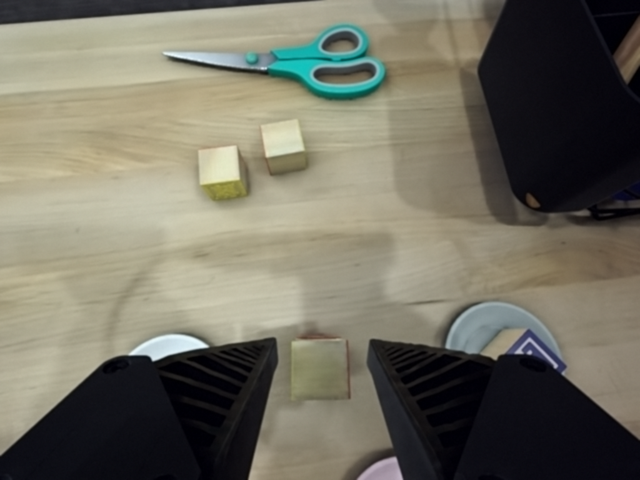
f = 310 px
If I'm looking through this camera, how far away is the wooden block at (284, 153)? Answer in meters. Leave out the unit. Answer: 0.231
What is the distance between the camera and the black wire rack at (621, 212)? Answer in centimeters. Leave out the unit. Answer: 22.6
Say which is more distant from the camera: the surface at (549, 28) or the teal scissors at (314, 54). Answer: teal scissors at (314, 54)
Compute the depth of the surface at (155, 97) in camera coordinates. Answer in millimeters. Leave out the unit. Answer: 280
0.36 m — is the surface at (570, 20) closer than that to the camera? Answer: yes
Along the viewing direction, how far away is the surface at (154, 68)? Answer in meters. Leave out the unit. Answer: 0.289
